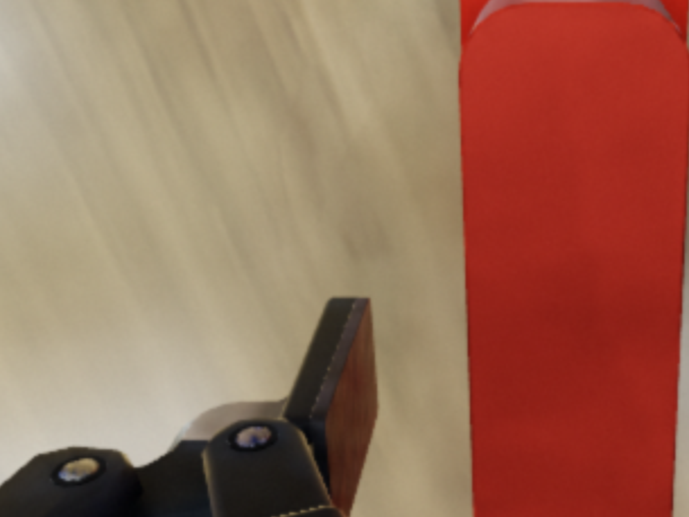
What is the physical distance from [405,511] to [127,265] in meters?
0.07

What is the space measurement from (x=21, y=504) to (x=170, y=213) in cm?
8.8

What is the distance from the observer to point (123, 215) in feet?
0.67

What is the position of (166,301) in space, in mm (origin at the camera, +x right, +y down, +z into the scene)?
(-33, 8, 208)

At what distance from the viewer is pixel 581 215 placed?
124 millimetres

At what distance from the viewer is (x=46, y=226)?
207 mm

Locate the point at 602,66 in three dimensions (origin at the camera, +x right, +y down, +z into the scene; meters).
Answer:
(0.030, -0.023, 0.116)

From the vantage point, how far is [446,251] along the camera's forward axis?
193 millimetres

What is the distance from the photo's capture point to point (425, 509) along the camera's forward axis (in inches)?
8.49

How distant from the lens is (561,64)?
11.7cm

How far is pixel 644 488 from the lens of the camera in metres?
0.14

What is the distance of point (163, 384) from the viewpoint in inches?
8.49

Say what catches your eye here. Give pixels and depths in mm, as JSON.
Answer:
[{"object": "red block", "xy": [583, 335], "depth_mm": 130}]
